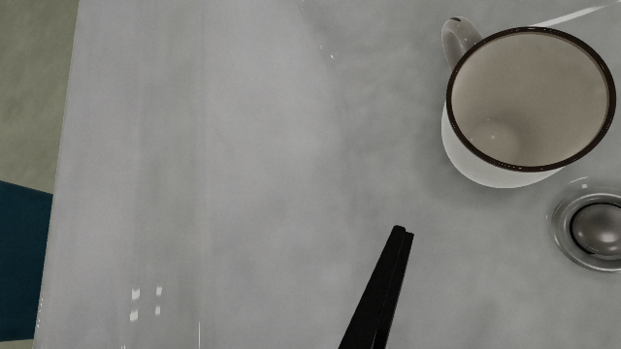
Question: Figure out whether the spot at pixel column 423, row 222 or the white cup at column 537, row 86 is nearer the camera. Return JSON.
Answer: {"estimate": "white cup at column 537, row 86"}

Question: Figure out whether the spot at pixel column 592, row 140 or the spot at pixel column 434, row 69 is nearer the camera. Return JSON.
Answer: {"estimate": "spot at pixel column 592, row 140"}

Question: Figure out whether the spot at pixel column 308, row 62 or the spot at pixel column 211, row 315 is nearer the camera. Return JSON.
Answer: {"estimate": "spot at pixel column 211, row 315"}

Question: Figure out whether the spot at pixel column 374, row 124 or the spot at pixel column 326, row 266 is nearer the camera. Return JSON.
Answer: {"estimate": "spot at pixel column 326, row 266"}

